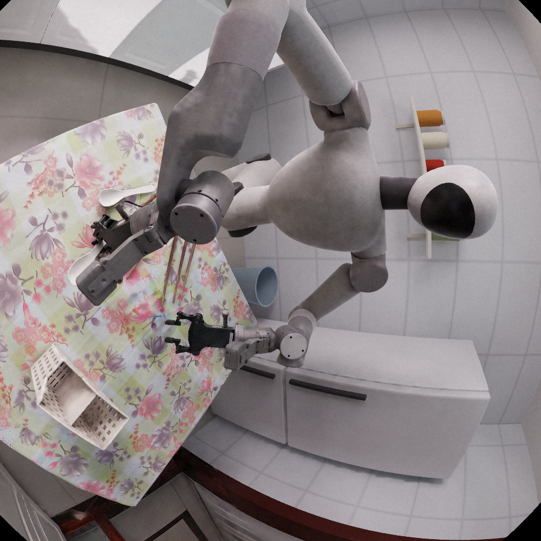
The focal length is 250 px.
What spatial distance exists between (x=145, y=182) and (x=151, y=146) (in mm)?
99

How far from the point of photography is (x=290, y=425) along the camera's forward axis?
1251 millimetres

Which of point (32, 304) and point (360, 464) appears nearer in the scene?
point (32, 304)

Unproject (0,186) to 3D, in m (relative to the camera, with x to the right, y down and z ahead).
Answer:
(-0.479, -0.144, 0.242)

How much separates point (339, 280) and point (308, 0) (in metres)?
1.873

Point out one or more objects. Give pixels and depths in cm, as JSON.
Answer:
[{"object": "white spoon", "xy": [111, 194], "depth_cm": 44.9}, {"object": "cream utensil holder", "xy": [67, 402], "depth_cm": 30.0}]

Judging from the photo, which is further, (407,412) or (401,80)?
(401,80)

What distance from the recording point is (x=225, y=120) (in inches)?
9.25

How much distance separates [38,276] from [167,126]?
0.370 meters

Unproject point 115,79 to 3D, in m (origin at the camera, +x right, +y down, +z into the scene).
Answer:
(-0.866, -1.067, 0.932)

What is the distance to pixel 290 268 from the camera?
1820 millimetres

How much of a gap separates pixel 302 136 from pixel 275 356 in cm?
143.9

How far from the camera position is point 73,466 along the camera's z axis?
1.062 feet

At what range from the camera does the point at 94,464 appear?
0.370m

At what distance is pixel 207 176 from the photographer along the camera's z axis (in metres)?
0.285

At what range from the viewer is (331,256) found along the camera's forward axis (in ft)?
5.374

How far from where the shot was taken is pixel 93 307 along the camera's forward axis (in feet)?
1.411

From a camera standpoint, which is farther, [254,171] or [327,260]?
[327,260]
